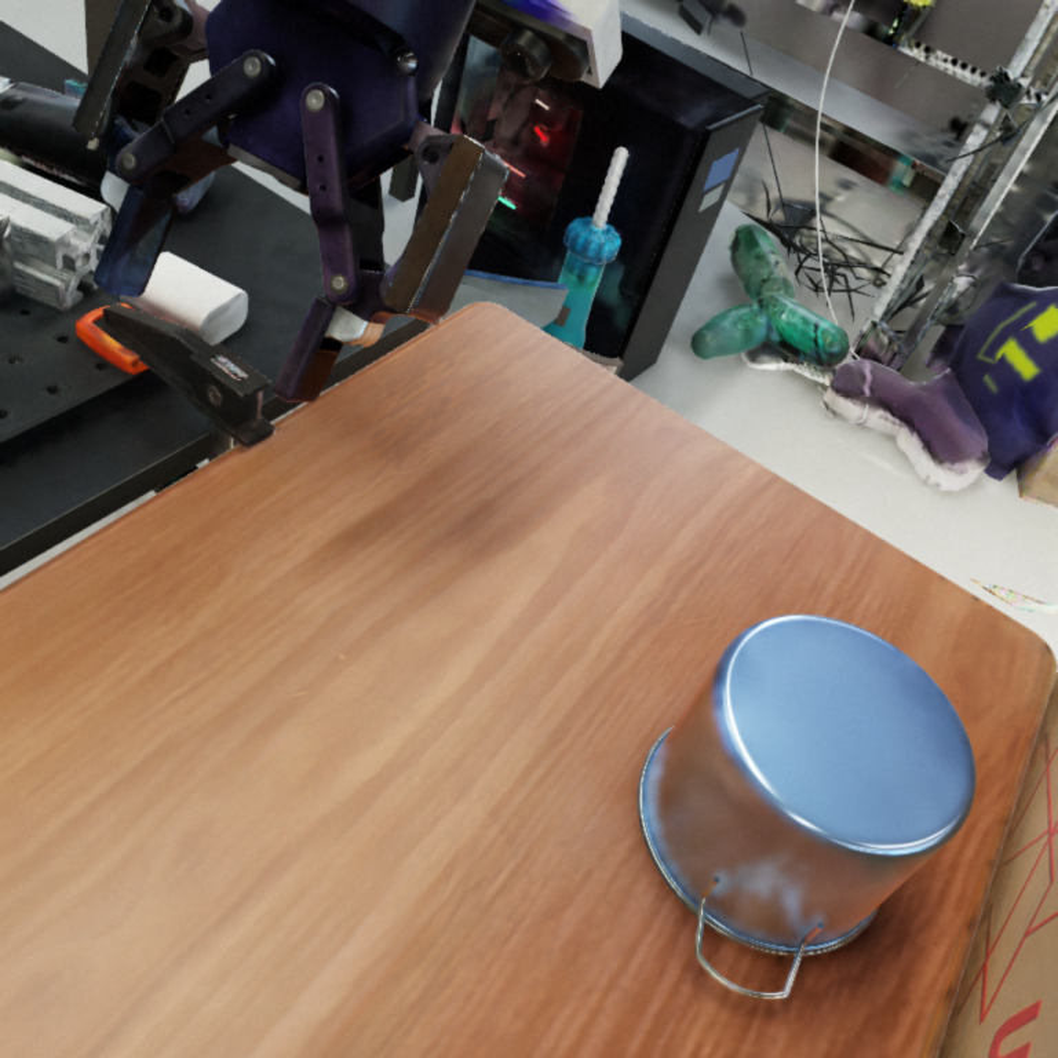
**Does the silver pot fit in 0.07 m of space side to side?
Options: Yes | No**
No

